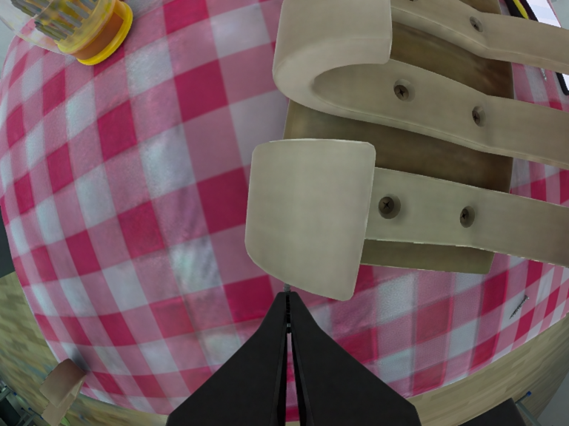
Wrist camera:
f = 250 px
> Need depth of pixel (295, 91) from the camera. I need it in cm. Number only.
6.1
> Give an estimate of the distance between pixel (251, 363) and pixel (392, 252). I need it in cm. Number only.
6.9
> How much distance separates the camera from pixel (231, 204), in cm? Number only.
12.9
> At what distance from the camera does pixel (230, 156) appear, in cm? Number only.
12.5
> how far apart pixel (295, 91) and pixel (208, 182)
I need it in cm. Number only.
8.1
